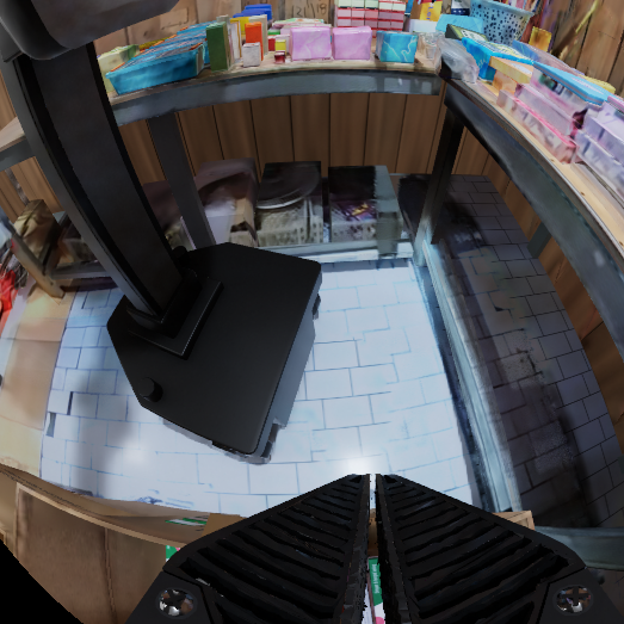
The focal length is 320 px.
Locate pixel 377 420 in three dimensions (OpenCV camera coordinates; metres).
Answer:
(0.195, 0.349, 0.961)

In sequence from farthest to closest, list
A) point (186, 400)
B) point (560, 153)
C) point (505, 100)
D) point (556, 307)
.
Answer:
point (556, 307) > point (186, 400) > point (505, 100) > point (560, 153)

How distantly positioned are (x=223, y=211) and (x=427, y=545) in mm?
1182

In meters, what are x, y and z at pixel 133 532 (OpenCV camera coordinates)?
(-0.122, 0.147, 0.154)

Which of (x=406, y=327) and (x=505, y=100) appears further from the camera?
(x=406, y=327)

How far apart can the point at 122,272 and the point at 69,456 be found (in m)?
0.90

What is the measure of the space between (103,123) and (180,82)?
0.28 m

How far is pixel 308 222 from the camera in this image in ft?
3.70

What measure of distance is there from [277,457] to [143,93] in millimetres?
1070

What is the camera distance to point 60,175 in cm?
38.8

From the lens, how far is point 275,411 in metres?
0.78

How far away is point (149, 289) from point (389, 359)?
774 millimetres

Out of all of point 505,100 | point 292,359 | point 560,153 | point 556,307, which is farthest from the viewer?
point 556,307

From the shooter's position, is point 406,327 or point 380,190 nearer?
point 406,327

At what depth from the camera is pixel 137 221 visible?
0.59 metres

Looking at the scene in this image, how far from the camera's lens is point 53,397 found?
3.396ft

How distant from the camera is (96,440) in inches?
37.57

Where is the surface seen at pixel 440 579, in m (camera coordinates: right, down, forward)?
(0.015, 0.038, 0.031)

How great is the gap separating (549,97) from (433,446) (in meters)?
0.97

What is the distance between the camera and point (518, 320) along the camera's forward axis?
1082 mm

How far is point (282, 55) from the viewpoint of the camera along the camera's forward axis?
1.869ft

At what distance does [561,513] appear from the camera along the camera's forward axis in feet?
2.25
